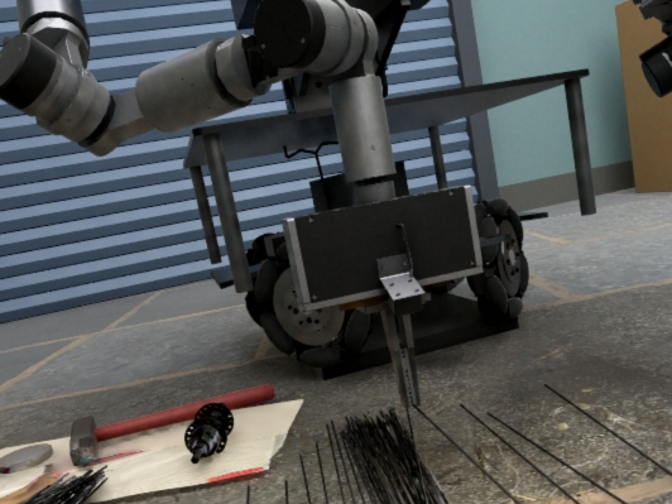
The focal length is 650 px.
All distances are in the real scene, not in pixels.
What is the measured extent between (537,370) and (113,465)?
0.479 m

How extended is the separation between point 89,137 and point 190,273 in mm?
1704

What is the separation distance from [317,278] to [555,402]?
0.930 ft

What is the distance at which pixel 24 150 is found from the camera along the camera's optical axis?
2179 mm

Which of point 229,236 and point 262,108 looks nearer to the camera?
point 229,236

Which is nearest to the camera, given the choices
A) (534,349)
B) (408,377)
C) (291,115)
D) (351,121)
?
(351,121)

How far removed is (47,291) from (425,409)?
6.270ft

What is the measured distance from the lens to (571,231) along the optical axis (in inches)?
71.27

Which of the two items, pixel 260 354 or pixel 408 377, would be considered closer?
pixel 408 377

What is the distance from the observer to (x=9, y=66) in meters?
0.592

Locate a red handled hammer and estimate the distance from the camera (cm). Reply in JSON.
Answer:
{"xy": [86, 445], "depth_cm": 69.9}

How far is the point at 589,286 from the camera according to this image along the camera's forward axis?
110.2 cm

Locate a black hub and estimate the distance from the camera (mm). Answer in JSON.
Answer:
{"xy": [212, 430], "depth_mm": 647}

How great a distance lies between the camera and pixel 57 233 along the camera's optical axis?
7.260 ft

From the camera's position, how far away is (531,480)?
1.595ft

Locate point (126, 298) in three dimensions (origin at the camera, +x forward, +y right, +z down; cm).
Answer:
(225.9, -71.5, 16.3)

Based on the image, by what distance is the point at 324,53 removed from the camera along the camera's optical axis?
1.590 ft

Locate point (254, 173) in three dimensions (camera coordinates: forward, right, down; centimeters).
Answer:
(236.4, -29.0, -27.9)

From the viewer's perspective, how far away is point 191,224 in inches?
91.54
